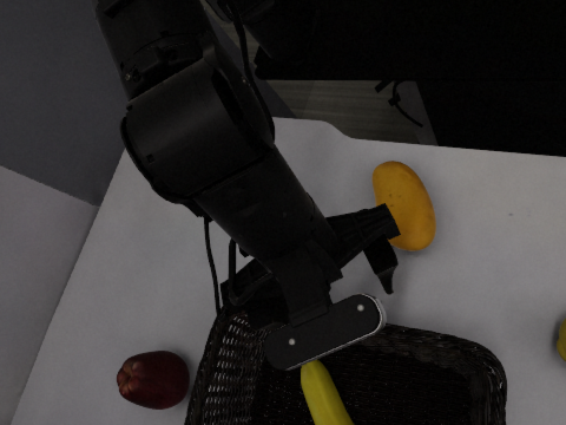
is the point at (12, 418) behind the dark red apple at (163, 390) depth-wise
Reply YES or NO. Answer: YES
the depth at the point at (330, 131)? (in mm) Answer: 616 millimetres
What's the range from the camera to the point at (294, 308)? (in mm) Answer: 265 millimetres
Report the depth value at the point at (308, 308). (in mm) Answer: 261 millimetres
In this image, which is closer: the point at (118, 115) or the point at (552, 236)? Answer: The point at (552, 236)
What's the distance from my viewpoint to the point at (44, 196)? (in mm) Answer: 706 millimetres
